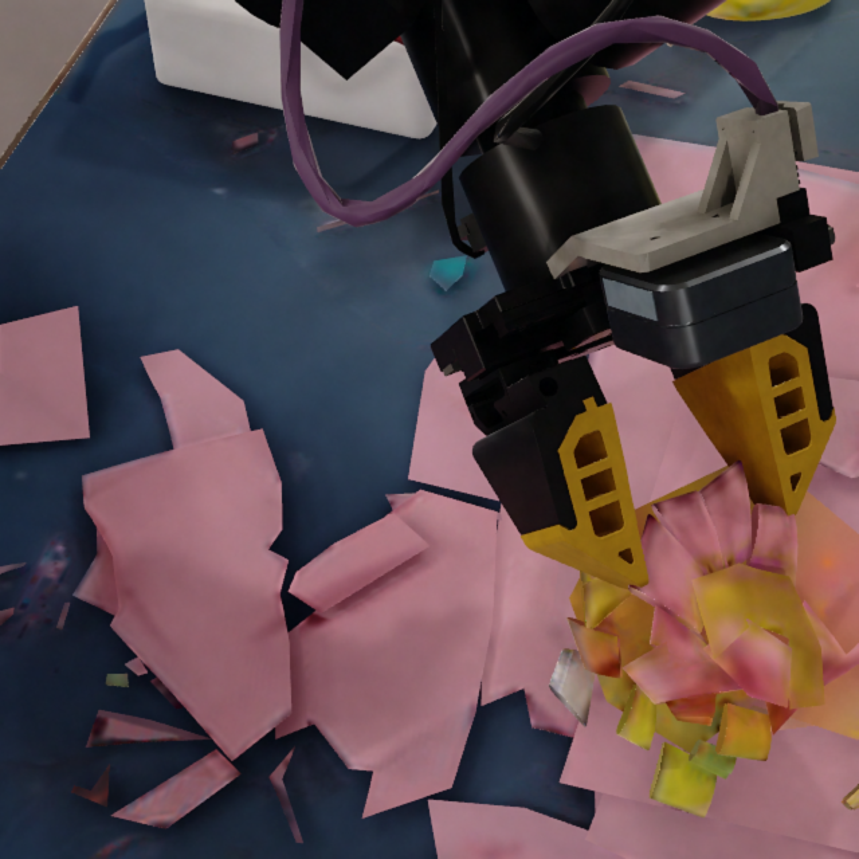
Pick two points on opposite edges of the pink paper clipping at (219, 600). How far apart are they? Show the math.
True size ≈ 6.2 cm
Endpoints: (110, 624), (281, 587)
Size in the image = √((281 - 110)² + (624 - 587)²) = 175 px
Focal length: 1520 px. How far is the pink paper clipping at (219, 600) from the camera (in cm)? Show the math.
Depth = focal length · true size / size in the image = 1520 · 6.2 / 175 = 53.9 cm
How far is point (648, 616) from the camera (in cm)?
49.8
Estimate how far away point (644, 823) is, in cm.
50.3
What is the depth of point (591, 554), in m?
0.462
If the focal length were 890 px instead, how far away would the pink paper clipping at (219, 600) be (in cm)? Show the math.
Depth = focal length · true size / size in the image = 890 · 6.2 / 175 = 31.5 cm
